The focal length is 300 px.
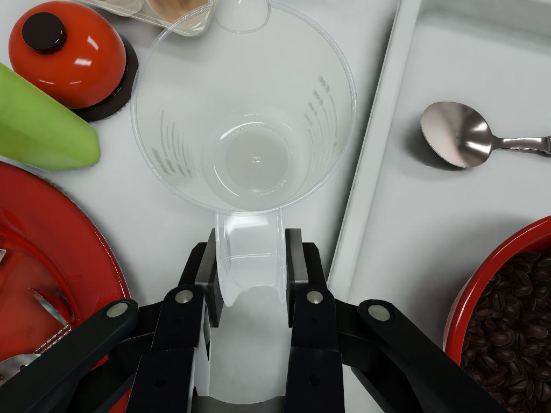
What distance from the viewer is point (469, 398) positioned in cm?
6.7

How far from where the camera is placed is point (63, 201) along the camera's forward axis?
0.18 meters

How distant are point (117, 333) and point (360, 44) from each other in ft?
0.74

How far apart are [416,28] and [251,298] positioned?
0.22m

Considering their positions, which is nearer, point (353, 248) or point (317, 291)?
point (317, 291)

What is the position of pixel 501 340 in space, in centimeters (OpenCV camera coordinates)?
(11.5, 6.9, 15.5)

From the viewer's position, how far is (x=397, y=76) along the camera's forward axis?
0.592 feet

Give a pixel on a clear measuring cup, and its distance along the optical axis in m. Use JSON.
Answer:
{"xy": [254, 112], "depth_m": 0.194}

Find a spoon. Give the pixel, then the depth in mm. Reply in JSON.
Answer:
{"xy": [454, 125], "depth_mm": 198}

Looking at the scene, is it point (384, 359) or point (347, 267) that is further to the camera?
point (347, 267)

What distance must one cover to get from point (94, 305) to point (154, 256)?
0.04 metres

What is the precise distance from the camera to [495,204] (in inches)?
7.77

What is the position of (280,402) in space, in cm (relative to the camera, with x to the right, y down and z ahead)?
(0.1, 4.4, 6.8)

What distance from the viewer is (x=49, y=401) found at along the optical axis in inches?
2.71

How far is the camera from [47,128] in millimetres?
158

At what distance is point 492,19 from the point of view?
0.673 feet

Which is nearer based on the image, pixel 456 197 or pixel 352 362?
pixel 352 362

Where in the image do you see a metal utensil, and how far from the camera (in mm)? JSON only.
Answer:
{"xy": [47, 303], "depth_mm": 189}

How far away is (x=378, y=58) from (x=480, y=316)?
17.6 centimetres

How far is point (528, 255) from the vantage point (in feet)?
0.53
